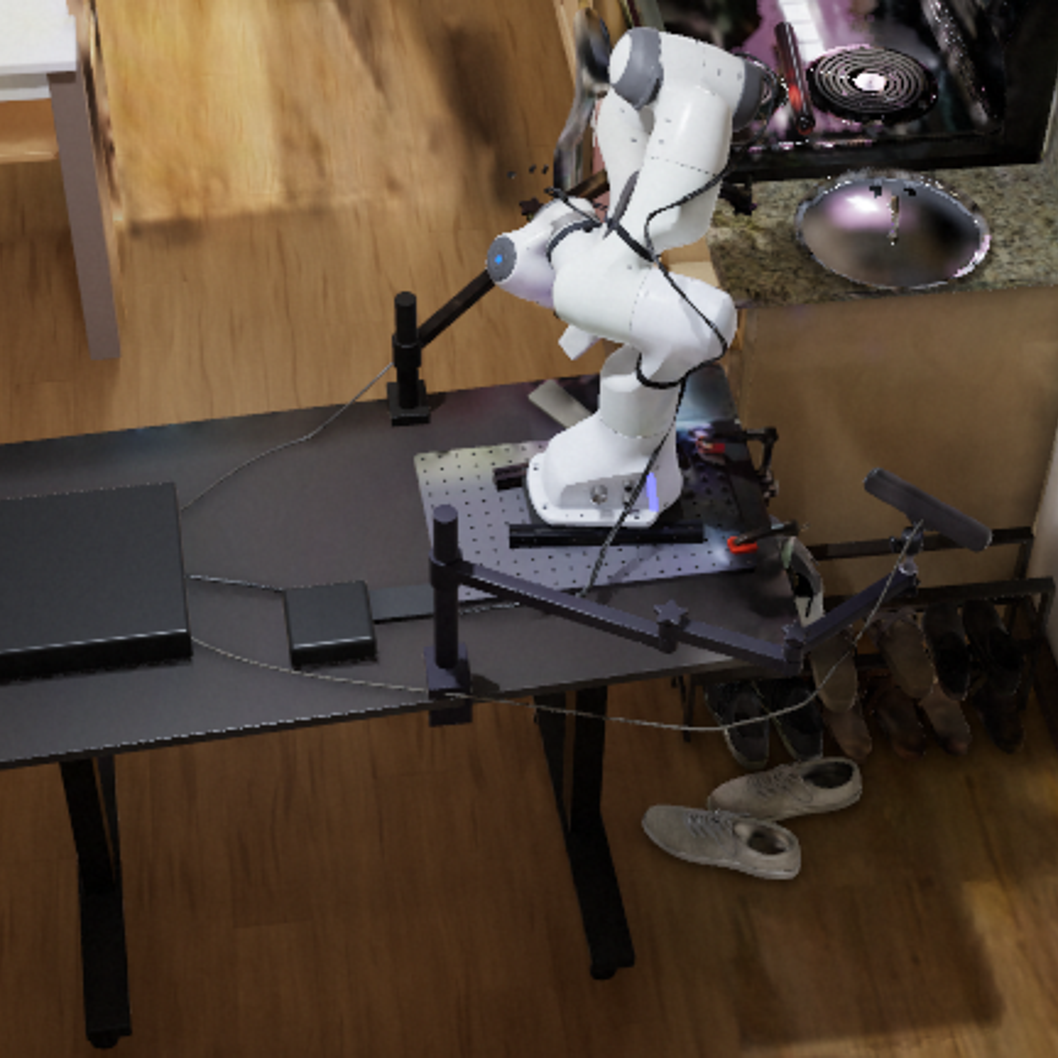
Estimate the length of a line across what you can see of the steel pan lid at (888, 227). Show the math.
True size ~ 31.7 cm
Edge pixels: (793, 227), (988, 227)
Apparent size = 988 - 793 = 195 px
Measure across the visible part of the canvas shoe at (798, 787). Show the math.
True size ~ 26.5 cm
Edge pixels: (708, 805), (859, 776)
Apparent size = sqrt((859 - 708)**2 + (805 - 776)**2) = 154 px
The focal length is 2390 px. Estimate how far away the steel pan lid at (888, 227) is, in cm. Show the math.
Distance from the camera = focal length * true size / apparent size = 2390 * 31.7 / 195 = 388.5 cm
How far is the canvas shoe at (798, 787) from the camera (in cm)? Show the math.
Distance from the camera = focal length * true size / apparent size = 2390 * 26.5 / 154 = 411.3 cm
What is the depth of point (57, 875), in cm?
400.3
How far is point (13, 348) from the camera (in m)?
4.92
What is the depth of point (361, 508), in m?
3.50
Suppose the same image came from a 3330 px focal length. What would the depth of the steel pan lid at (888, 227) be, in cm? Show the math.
Distance from the camera = focal length * true size / apparent size = 3330 * 31.7 / 195 = 541.3 cm
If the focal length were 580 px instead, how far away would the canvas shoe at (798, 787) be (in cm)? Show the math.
Distance from the camera = focal length * true size / apparent size = 580 * 26.5 / 154 = 99.8 cm
